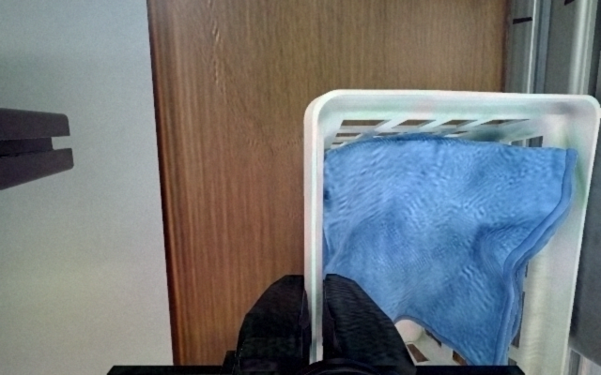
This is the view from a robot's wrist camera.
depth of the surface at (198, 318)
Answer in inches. roughly 6.6in
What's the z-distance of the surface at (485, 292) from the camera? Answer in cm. roughly 15.0cm
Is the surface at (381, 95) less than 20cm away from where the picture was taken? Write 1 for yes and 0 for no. 1
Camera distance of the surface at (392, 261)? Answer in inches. roughly 6.5in
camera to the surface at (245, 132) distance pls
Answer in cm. roughly 15.9cm
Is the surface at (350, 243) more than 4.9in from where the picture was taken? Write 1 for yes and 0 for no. 1
